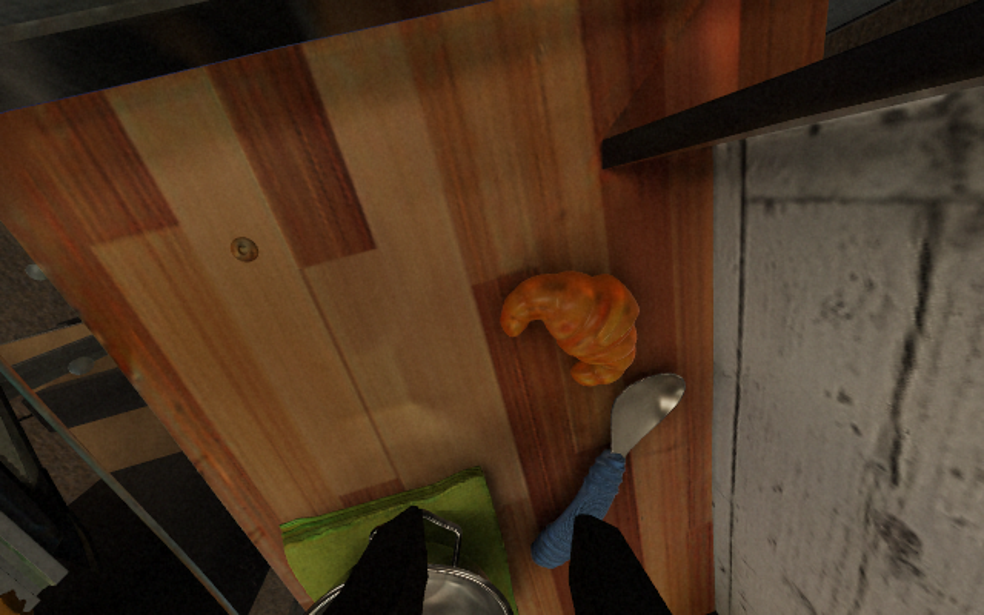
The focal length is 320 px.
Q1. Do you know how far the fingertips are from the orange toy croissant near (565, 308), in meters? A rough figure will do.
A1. ~0.07 meters

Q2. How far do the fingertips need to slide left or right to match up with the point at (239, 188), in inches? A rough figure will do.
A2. Left: 3 inches

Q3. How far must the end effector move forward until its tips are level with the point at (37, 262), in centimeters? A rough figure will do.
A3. ~4 centimeters

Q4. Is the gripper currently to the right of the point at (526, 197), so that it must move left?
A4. Nope

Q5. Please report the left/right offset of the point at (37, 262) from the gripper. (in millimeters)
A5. Left: 151 millimeters

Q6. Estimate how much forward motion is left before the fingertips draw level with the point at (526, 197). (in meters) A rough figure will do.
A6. ~0.07 meters

